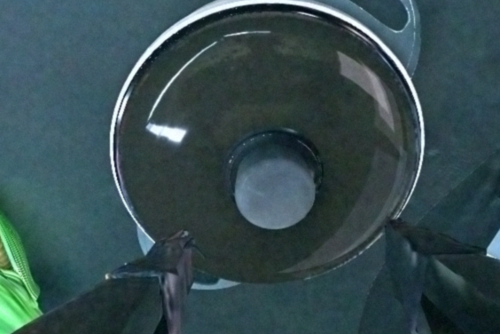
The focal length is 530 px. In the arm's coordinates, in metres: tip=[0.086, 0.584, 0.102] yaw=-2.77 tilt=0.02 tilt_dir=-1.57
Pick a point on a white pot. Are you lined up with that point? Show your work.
White pot: at (406, 44)
Where the gripper would land: (285, 187)
Offset right in the image ≈ 0.046 m
Offset up in the image ≈ 0.033 m
Image right, in the arm's axes = (cos(yaw), sin(yaw)) = (cos(-2.77), sin(-2.77)) = (-0.932, -0.363)
Image up, in the arm's axes = (-sin(yaw), cos(yaw)) = (0.363, -0.932)
Move = offset right × image right + offset up × image up = 0.046 × (-0.932, -0.363) + 0.033 × (0.363, -0.932) = (-0.031, -0.047) m
Goal = tip + move = (0.086, 0.584) + (-0.031, -0.047) = (0.055, 0.537) m
Distance to move = √((-0.031)² + (-0.047)²) = 0.056 m
Lined up (within 0.02 m)? 0.056 ≥ 0.02, so no
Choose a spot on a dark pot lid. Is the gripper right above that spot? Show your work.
Dark pot lid: at (251, 100)
Where the gripper would land: (285, 187)
Offset right in the image ≈ -0.009 m
Offset up in the image ≈ 0.023 m
Image right, in the arm's axes = (cos(yaw), sin(yaw)) = (cos(-2.77), sin(-2.77)) = (-0.932, -0.363)
Image up, in the arm's axes = (-sin(yaw), cos(yaw)) = (0.363, -0.932)
Move = offset right × image right + offset up × image up = -0.009 × (-0.932, -0.363) + 0.023 × (0.363, -0.932) = (0.017, -0.018) m
Goal = tip + move = (0.086, 0.584) + (0.017, -0.018) = (0.103, 0.566) m
Distance to move = √(0.017² + (-0.018)²) = 0.025 m
Lined up (within 0.02 m)? 0.025 ≥ 0.02, so no
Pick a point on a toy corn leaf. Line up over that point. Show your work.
Toy corn leaf: at (19, 264)
Where the gripper would land: (285, 187)
Offset right in the image ≈ -0.125 m
Offset up in the image ≈ -0.069 m
Image right, in the arm's axes = (cos(yaw), sin(yaw)) = (cos(-2.77), sin(-2.77)) = (-0.932, -0.363)
Image up, in the arm's axes = (-sin(yaw), cos(yaw)) = (0.363, -0.932)
Move = offset right × image right + offset up × image up = -0.125 × (-0.932, -0.363) + (-0.069) × (0.363, -0.932) = (0.091, 0.110) m
Goal = tip + move = (0.086, 0.584) + (0.091, 0.110) = (0.177, 0.694) m
Distance to move = √(0.091² + 0.110²) = 0.143 m
Already lined up (within 0.02 m)? 0.143 ≥ 0.02, so no
